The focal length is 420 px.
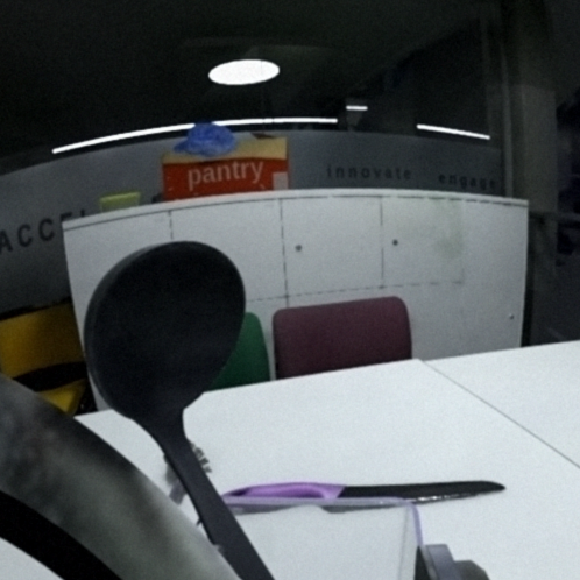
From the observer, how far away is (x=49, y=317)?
5.269 feet

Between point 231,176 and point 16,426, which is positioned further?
point 231,176

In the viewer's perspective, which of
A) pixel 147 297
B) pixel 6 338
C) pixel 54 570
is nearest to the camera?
pixel 54 570

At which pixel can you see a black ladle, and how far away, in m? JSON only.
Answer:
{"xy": [153, 347], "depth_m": 0.223}

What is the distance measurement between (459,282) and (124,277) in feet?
5.852

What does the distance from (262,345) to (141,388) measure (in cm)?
114.5

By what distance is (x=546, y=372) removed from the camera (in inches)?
28.69

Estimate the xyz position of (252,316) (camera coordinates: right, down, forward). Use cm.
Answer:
(-12.1, 8.3, 135.9)

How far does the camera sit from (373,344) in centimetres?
140.5

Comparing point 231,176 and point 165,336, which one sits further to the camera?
point 231,176

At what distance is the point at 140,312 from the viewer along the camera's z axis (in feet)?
0.714

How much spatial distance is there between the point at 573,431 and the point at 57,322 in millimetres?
1791

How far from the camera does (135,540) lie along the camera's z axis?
16 millimetres

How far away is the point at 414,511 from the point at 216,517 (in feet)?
0.303

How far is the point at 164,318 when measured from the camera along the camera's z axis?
0.228 meters

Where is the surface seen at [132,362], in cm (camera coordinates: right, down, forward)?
(-8.3, 3.4, 21.0)

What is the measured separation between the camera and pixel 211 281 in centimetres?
22.6

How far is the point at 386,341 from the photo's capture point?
1.404 metres
